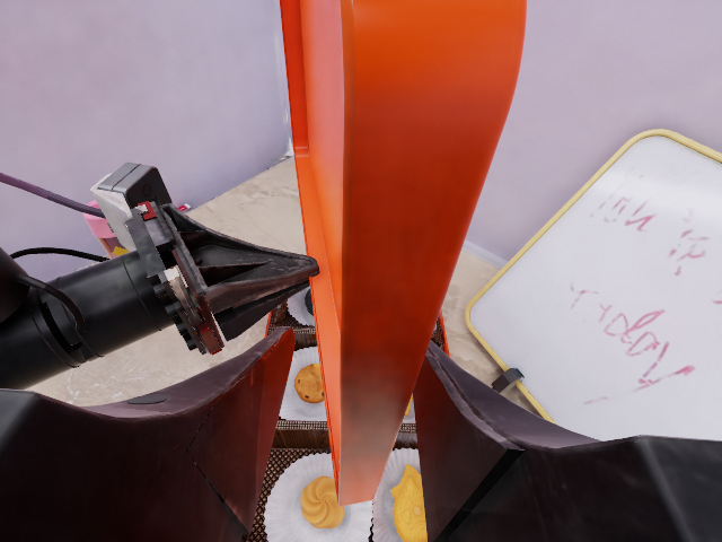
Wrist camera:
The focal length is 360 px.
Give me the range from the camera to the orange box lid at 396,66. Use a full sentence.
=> In this image, the depth of the orange box lid at 396,66 is roughly 3.0 cm.
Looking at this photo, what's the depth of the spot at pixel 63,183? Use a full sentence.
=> The camera is separated from the spot at pixel 63,183 by 49.7 cm.
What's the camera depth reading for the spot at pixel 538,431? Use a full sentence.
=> The camera's distance to the spot at pixel 538,431 comes out to 6.6 cm.
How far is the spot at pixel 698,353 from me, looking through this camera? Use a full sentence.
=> Relative to the camera, the spot at pixel 698,353 sits at a depth of 31.1 cm.
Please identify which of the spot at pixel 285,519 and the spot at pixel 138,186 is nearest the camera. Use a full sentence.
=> When the spot at pixel 285,519 and the spot at pixel 138,186 are compared by distance to the camera, the closer is the spot at pixel 138,186.
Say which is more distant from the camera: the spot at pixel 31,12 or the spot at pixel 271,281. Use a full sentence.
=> Seen from the camera, of the spot at pixel 31,12 and the spot at pixel 271,281 the further one is the spot at pixel 31,12.
